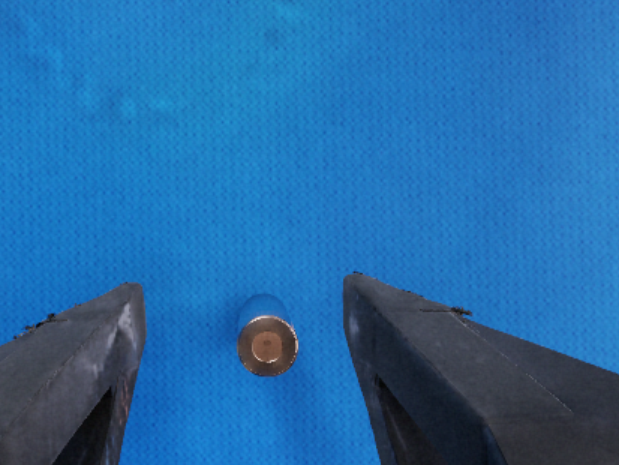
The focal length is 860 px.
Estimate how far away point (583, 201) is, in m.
0.214
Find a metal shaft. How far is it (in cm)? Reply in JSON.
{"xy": [264, 336], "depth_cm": 16.6}
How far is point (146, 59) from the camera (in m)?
0.217
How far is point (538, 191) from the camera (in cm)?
21.4
